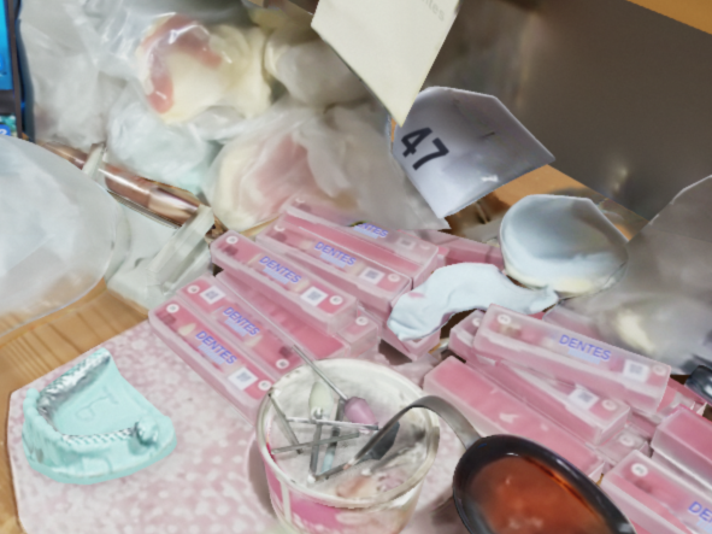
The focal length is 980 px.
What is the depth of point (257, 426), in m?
0.425
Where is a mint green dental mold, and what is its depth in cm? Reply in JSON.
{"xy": [94, 428], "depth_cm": 47.7}
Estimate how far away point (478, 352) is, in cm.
47.9
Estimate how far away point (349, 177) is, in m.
0.555
